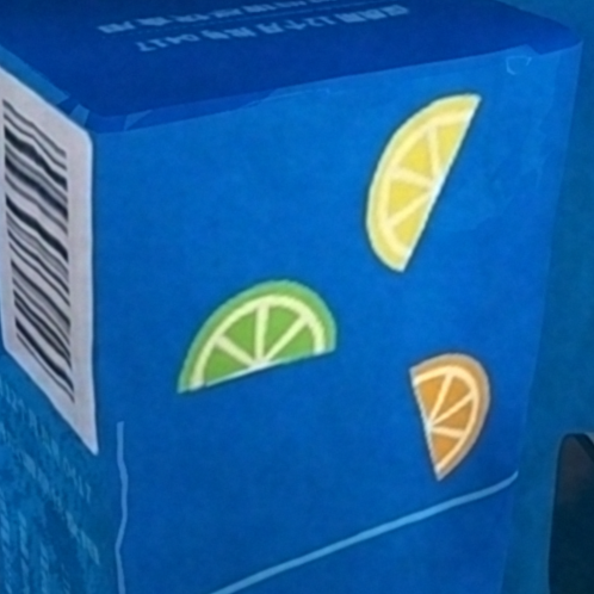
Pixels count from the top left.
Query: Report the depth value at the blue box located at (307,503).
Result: roughly 15.4 cm
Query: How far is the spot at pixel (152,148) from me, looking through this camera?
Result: roughly 12.1 cm
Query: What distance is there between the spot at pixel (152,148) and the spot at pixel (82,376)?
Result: roughly 2.6 cm
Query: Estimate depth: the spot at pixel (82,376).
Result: roughly 13.2 cm
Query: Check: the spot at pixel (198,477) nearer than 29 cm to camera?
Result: yes
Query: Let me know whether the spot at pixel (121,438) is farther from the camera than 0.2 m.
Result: no
